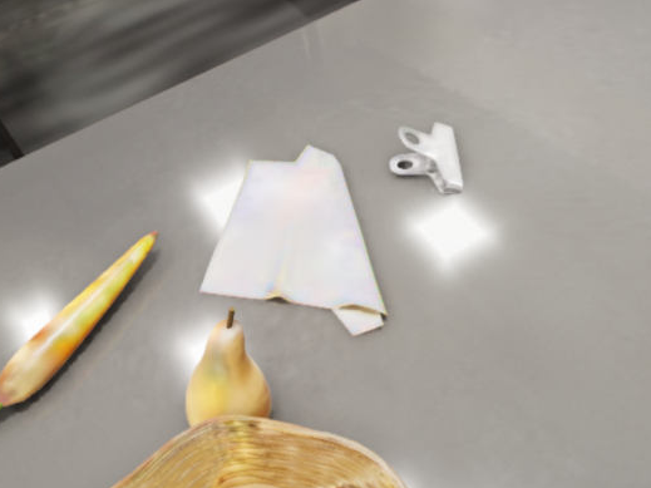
Q1. I want to know how far the orange carrot at (14, 380) is from the camera. (Unit: millimeters) Digits only.
A1. 540

Q2. How much distance lies between the orange carrot at (14, 380) and the folded white napkin at (277, 217), point to point, in millimeters? Digits only.
A2. 264

Q3. What's the camera depth reading for the folded white napkin at (277, 217), in millimeters? Digits only.
A3. 640

Q4. Tell me how far into the scene the spot at (217, 418) sits, measured from the camera. (Unit: millimeters) Digits only.
A4. 464

